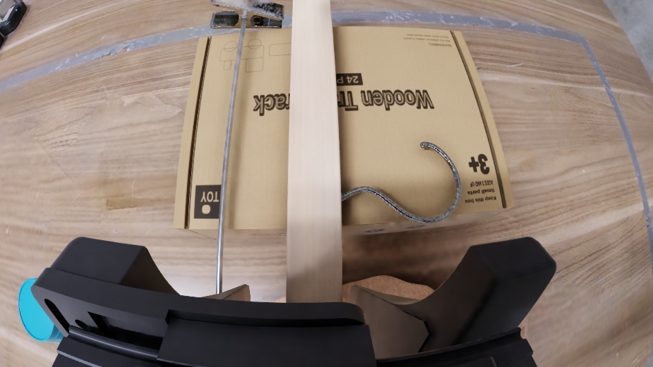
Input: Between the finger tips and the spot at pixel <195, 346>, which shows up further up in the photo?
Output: The finger tips
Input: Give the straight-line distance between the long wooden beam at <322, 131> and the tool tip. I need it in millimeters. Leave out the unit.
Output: 89
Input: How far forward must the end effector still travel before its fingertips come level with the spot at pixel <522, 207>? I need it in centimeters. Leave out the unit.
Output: 6.5
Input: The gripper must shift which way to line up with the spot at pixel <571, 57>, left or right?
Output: right
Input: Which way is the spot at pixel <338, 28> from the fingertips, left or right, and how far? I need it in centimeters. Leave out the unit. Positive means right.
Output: +3.0
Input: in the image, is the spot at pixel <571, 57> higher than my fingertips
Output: Yes
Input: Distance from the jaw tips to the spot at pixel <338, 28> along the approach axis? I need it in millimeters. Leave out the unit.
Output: 122
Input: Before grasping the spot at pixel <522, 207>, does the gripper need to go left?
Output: No
